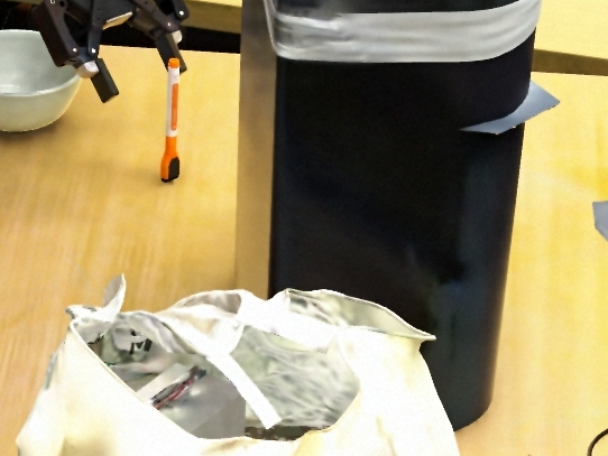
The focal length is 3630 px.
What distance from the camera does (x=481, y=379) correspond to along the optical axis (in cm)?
296.1

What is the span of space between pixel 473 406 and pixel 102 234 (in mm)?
428

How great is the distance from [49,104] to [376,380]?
0.78 metres

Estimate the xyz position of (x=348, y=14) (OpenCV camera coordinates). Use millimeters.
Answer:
(33, -162, 2740)

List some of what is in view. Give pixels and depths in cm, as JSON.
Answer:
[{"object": "bowl", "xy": [8, 62], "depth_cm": 342.5}]

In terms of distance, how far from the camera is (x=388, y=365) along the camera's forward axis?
265.3 cm

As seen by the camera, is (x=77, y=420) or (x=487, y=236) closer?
(x=77, y=420)

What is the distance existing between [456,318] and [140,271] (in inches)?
14.74

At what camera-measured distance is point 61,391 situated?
8.475 feet

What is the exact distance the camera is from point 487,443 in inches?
116.31

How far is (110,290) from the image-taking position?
2686 millimetres

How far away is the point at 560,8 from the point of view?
11.932 ft

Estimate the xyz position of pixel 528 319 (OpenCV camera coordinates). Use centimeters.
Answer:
(19.4, 7.9, 312.5)

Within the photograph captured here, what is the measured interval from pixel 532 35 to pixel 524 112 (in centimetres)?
6.1

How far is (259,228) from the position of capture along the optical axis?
2.93m

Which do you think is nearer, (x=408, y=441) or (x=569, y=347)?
(x=408, y=441)

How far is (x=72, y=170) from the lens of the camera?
331.6 cm

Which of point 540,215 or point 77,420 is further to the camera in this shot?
point 540,215
